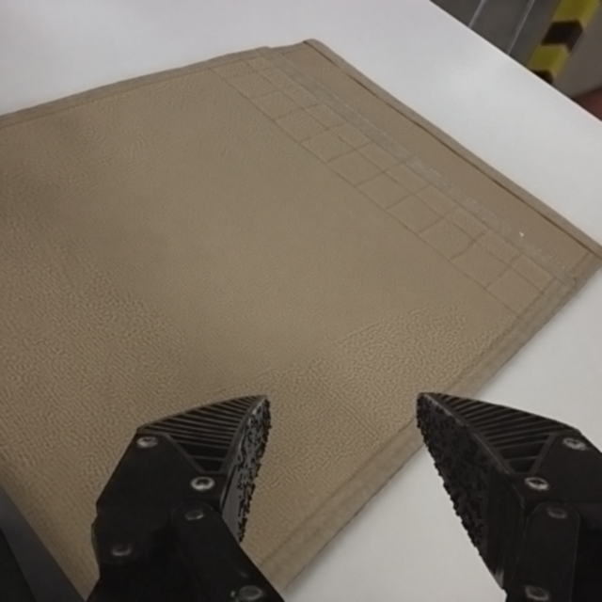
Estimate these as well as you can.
The estimated distance from the surface at (x=40, y=286) to the surface at (x=57, y=266) is 0.6 inches.
The camera's distance to the surface at (x=440, y=560) is greater than its distance to the surface at (x=237, y=420) by 4.9 inches.
The surface at (x=40, y=286) is at a depth of 12.7 inches.
From the camera's viewpoint, the closer of the surface at (x=514, y=375) and the surface at (x=273, y=83) is the surface at (x=514, y=375).
Between the surface at (x=137, y=0) and the surface at (x=57, y=266), the one lying at greater depth is the surface at (x=137, y=0).
